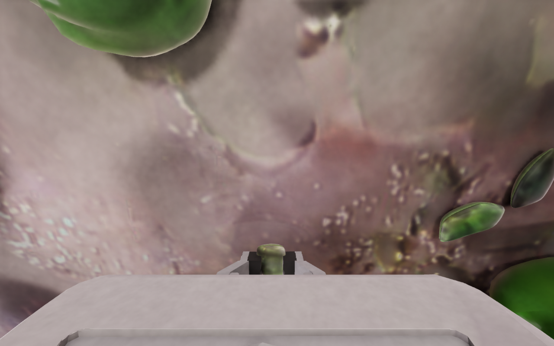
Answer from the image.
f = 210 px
Q1. Is pixel (429, 305) nearer to the point the photo was taken from than pixel (525, 297)? (yes/no)
A1. Yes

Q2. depth from camera for the pepper scrap seen at (533, 182)
Answer in centimetres. Reply in plain English.
A2. The depth is 16 cm.

Q3. Quick one: depth of pixel (281, 249), in centimetres? Reply in plain English.
A3. It's about 15 cm away.

Q4. Report the depth value at pixel (372, 344). Answer in centimetres. Reply in plain English.
A4. Around 8 cm.

Q5. From where this photo was taken, how far away is pixel (552, 151), in centimetres? Reply in plain English.
A5. Roughly 16 cm from the viewpoint.

Q6. Along the camera's viewing axis, how much farther is pixel (300, 269) than pixel (82, 298), in centimetres? Reply in plain English.
A6. It's 5 cm deeper.

Q7. In the actual world, the pepper scrap seen at (533, 182) is how far from pixel (281, 249), in centimetres? Reply in plain English.
A7. It's about 20 cm.

